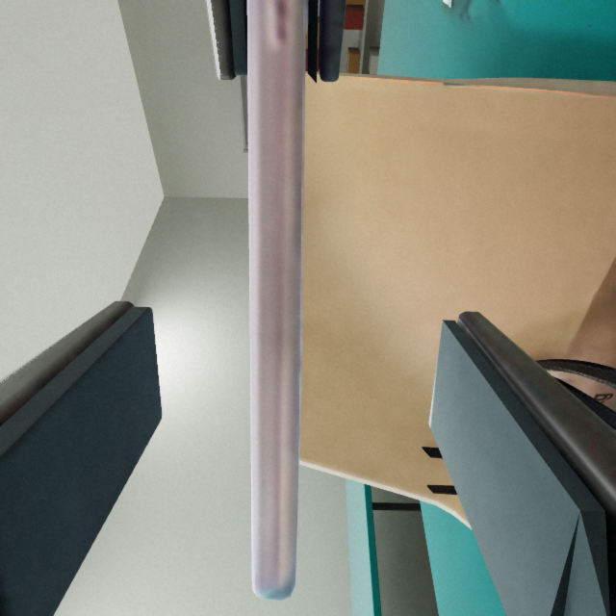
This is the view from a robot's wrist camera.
(1) does the camera sit more than 4 centimetres from the phone near column 281, row 28
Reply YES or NO.
Solution: YES
(2) Estimate how far from the lens the spot at column 573, row 345 is.
Solution: 38.8 centimetres
(3) From the camera, how far is the spot at column 483, row 154?
Solution: 32.1 centimetres
(4) Check whether the spot at column 293, row 537 lies at a greater depth than the spot at column 252, row 53. Reply YES or NO.
Solution: YES
